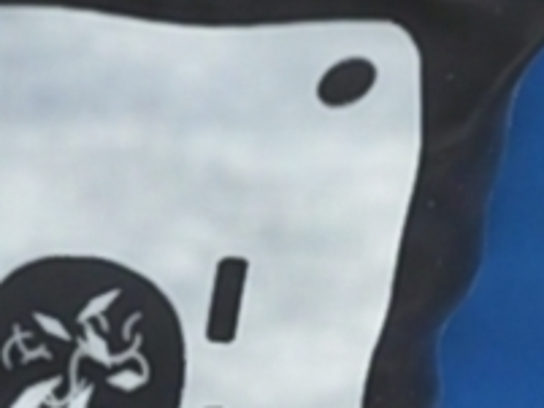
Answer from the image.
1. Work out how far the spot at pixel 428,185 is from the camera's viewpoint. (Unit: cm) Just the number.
13.0
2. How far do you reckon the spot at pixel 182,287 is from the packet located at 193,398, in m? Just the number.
0.014
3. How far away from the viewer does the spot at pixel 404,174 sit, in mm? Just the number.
129
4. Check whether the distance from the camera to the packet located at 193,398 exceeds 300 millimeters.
No
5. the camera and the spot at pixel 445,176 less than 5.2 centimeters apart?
No
